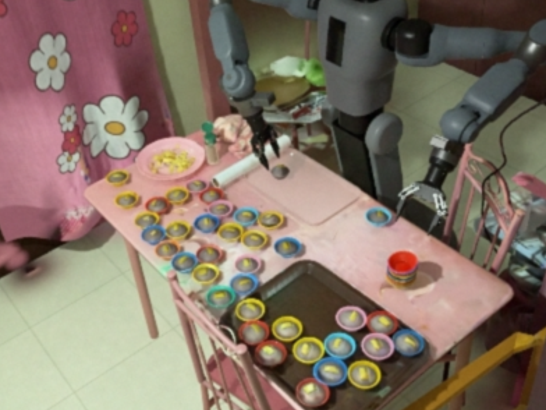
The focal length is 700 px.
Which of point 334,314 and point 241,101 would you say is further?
point 241,101

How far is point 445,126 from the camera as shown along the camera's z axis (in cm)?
183.2

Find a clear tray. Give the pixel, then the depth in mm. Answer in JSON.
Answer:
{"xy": [308, 184], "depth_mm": 2283}

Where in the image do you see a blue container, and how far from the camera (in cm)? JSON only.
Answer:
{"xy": [328, 373], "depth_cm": 169.1}

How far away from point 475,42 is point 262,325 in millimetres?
968

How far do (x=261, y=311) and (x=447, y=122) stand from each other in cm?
69.5

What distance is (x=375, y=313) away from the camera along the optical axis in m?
1.832

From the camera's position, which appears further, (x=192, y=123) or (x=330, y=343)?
(x=192, y=123)

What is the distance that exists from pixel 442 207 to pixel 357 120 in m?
0.582

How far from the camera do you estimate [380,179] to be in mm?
2449

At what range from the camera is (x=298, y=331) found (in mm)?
1808

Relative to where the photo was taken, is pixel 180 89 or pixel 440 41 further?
pixel 180 89

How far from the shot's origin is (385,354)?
1.736 meters

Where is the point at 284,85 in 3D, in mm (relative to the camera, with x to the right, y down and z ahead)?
(58, -576, 3355)

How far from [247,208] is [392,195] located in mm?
633

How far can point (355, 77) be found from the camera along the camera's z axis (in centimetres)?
213.3

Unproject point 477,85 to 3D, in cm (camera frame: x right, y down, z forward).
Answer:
(54.1, -31.6, 186.5)

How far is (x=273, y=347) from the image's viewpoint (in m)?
1.757

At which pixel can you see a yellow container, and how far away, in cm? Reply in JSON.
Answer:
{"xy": [371, 375], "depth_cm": 168.2}

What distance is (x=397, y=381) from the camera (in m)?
1.682
